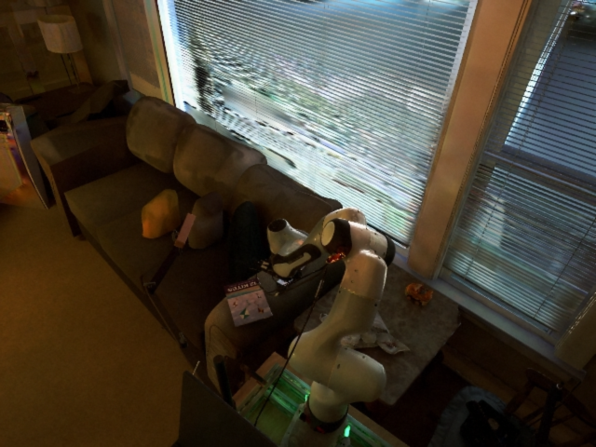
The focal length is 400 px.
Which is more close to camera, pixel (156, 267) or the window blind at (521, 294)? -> window blind at (521, 294)
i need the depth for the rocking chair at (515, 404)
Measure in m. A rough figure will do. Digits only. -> 1.5
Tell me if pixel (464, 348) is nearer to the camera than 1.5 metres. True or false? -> False
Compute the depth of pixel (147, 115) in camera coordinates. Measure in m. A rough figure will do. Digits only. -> 2.7
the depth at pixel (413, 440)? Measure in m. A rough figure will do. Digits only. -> 2.0
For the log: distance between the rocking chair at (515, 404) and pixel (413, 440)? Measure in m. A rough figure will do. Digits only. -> 0.6
